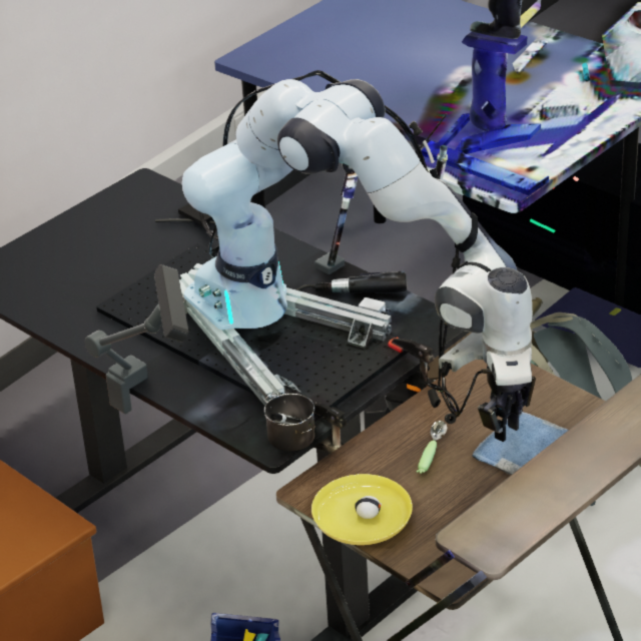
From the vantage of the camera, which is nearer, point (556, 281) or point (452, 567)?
point (452, 567)

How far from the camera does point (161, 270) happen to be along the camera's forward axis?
3286mm

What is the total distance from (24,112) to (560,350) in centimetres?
144.8

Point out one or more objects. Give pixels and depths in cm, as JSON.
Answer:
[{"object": "metal pot", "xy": [301, 438], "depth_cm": 348.6}, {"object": "black cylinder", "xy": [389, 277], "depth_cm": 387.6}, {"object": "yellow plate", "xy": [325, 507], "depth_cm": 340.9}, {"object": "green handled spoon", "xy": [427, 460], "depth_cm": 348.4}]

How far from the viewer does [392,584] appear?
13.732ft

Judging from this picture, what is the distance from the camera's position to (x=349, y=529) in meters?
3.355

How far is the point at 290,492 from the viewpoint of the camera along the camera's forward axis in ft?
11.330

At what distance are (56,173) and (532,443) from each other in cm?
176.5

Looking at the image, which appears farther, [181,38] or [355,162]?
[181,38]

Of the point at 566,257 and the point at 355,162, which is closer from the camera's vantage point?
the point at 355,162

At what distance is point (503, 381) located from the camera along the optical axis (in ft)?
10.733

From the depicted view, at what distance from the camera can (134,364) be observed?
3683 millimetres

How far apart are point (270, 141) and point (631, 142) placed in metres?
1.603

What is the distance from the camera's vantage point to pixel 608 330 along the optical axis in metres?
4.799

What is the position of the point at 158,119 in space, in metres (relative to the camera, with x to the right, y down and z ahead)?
(-0.440, -0.546, 5.032)

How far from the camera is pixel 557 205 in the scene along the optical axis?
16.438ft

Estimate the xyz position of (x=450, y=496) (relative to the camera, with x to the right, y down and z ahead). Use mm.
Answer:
(240, 325, 3424)

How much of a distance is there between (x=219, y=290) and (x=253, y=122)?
0.459 m
